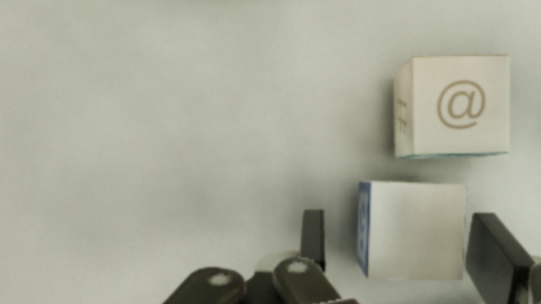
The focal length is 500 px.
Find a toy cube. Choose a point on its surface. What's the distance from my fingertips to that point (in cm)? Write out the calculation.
Where the fingertips would meet: at (393, 234), depth ≈ 17.3 cm
Toy cube: at (386, 229), depth ≈ 15.4 cm
Ahead = object depth - fingertip depth = 15.4 - 17.3 = -1.9 cm
Right of the fingertips ≈ -0.5 cm
Down from the fingertips ≈ -0.3 cm
Distance = √(ahead² + right² + down²) = √((-1.9)² + (-0.5)² + (-0.3)²) = 2.0 cm
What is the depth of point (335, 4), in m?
0.179
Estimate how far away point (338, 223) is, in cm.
18.4
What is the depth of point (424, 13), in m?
0.180
